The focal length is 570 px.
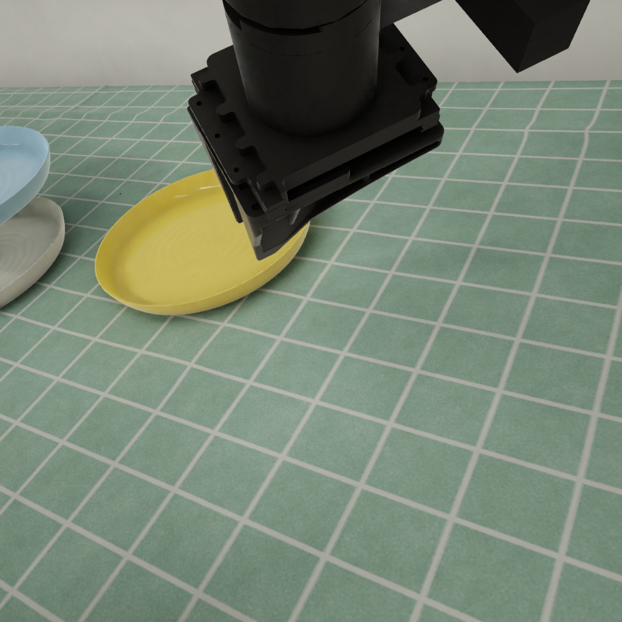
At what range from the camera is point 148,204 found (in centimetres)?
52.0

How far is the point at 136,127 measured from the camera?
69.3 centimetres

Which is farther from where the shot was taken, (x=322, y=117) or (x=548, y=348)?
(x=548, y=348)

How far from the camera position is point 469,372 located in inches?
12.73

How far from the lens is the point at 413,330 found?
356mm

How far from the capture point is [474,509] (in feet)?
0.88

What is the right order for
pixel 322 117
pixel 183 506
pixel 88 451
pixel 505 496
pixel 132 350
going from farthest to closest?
pixel 132 350 → pixel 88 451 → pixel 183 506 → pixel 505 496 → pixel 322 117

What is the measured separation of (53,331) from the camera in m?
0.44

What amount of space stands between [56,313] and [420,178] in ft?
1.03

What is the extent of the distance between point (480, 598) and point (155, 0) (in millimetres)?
712

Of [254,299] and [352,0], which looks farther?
[254,299]

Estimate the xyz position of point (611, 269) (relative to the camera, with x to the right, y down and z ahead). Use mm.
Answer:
(185, -25, 353)

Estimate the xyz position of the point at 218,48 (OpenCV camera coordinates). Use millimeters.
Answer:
(-112, -317, 692)

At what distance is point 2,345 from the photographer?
0.45 m

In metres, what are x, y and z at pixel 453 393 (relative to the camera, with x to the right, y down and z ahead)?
(0.079, 0.045, 0.316)

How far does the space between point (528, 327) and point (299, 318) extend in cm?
14.5

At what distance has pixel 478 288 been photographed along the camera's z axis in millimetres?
369

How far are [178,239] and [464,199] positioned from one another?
23.6cm

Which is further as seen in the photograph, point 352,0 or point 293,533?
point 293,533

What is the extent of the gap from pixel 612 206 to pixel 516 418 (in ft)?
0.62

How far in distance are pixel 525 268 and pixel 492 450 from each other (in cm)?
13.8

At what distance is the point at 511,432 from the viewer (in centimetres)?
29.1

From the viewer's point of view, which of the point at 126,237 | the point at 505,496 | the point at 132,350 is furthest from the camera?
the point at 126,237
